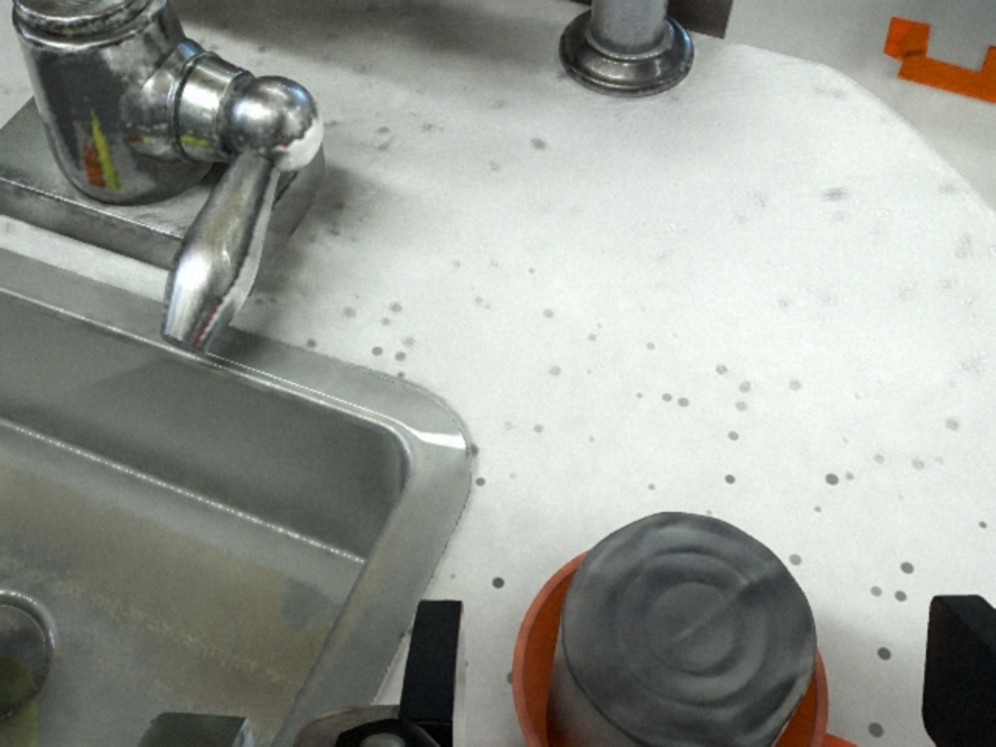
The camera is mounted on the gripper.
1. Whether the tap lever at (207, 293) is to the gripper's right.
no
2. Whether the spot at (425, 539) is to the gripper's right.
no
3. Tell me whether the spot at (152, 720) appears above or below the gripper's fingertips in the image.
below
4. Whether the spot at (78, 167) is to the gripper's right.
no
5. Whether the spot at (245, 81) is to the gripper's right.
no
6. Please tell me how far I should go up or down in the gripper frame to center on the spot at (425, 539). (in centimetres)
down: 2.2 cm
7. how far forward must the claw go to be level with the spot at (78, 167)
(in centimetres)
14.1 cm
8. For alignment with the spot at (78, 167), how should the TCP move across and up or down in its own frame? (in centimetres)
left: 14.1 cm, up: 6.3 cm
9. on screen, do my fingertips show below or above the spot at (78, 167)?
below
